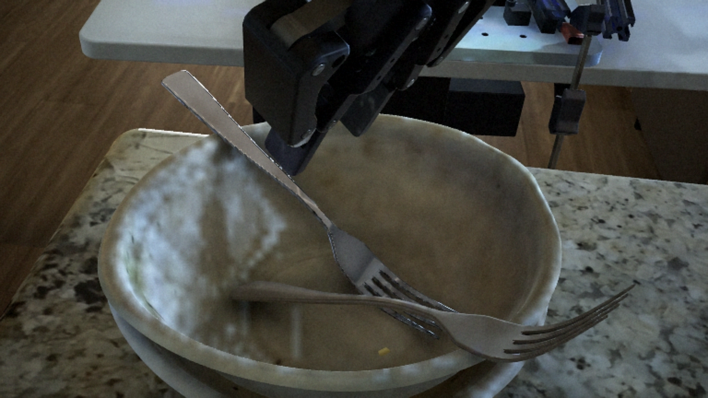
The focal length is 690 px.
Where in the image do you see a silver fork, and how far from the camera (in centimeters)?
(351, 262), 35.5 centimeters

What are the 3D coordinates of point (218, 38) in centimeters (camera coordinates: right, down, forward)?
(-13.2, -15.7, 67.6)

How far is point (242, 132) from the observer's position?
0.379 metres

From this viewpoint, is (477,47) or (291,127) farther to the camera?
(477,47)

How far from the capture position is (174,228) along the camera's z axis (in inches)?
13.68

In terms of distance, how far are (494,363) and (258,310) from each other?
12.1cm

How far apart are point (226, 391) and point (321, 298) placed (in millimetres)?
63

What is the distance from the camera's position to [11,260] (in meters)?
1.633

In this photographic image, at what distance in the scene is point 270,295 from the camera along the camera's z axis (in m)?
0.328

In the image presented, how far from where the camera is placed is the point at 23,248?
1666mm

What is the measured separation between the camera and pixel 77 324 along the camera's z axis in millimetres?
355

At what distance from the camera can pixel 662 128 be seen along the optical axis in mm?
1862

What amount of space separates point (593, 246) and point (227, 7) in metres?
0.475

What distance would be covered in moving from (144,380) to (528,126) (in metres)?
2.014

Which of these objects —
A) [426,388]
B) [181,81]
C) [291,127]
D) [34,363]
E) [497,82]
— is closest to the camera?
[291,127]

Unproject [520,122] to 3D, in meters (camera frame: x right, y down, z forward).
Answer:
(0.535, -0.244, 2.222)

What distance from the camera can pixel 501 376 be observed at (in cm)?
27.4

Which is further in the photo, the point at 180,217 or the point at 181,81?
the point at 181,81
